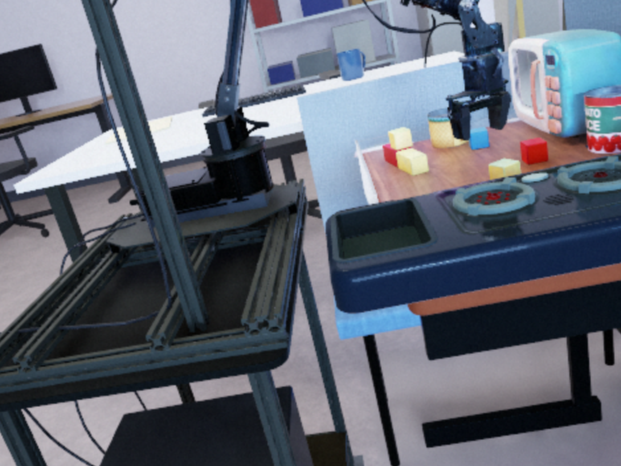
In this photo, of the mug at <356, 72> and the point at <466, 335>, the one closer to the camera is the point at <466, 335>.
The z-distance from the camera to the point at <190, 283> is 24.1 in.
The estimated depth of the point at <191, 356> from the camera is 22.6 in.
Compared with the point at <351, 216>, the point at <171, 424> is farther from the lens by 5.0 in.
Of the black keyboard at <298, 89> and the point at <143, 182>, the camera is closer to the point at <143, 182>.
